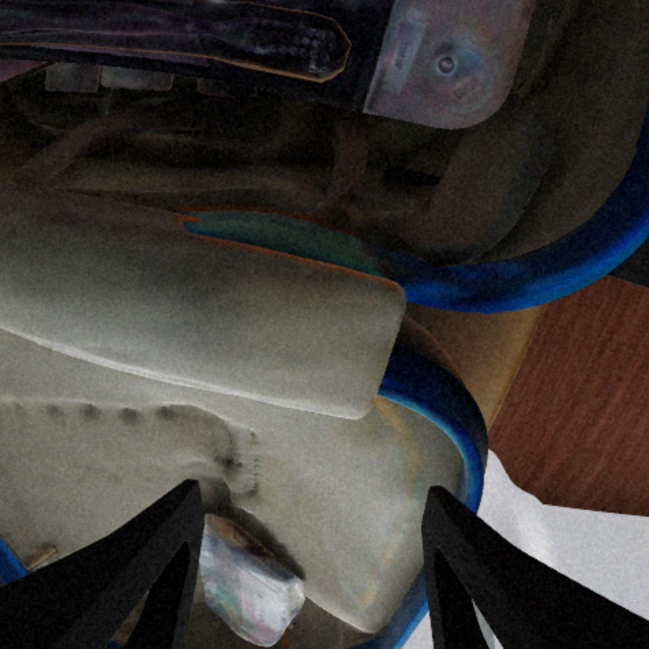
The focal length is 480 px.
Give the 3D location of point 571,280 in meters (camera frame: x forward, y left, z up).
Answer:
(0.104, -0.059, 0.010)

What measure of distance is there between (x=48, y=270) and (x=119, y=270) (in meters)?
0.024

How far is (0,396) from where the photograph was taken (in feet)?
0.726

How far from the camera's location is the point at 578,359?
105.8cm

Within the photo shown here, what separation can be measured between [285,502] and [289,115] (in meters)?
0.201

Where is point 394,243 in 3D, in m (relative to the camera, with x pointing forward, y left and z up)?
(0.141, -0.021, 0.024)

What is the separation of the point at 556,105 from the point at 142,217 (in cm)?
14.8

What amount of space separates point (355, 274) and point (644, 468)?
151.6 cm

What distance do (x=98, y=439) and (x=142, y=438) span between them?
0.089ft

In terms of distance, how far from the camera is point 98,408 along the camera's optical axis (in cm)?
24.2

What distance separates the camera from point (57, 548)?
0.315m

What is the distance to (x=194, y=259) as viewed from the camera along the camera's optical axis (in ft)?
0.367

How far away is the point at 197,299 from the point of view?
114 mm

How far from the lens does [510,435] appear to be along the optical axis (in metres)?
1.182

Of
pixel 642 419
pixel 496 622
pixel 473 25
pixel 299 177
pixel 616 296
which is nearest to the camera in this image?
pixel 496 622

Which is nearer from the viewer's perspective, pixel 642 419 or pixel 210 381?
pixel 210 381

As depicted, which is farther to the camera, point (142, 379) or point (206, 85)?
point (142, 379)

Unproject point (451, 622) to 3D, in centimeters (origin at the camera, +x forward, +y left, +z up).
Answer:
(8.3, -2.6, -6.1)

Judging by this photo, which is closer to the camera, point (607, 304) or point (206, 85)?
point (206, 85)

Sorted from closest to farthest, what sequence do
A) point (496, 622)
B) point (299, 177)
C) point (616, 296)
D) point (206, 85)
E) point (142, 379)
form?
1. point (496, 622)
2. point (206, 85)
3. point (299, 177)
4. point (142, 379)
5. point (616, 296)

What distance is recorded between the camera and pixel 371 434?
0.190 m

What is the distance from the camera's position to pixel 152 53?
0.410ft

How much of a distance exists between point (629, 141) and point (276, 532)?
0.279 m
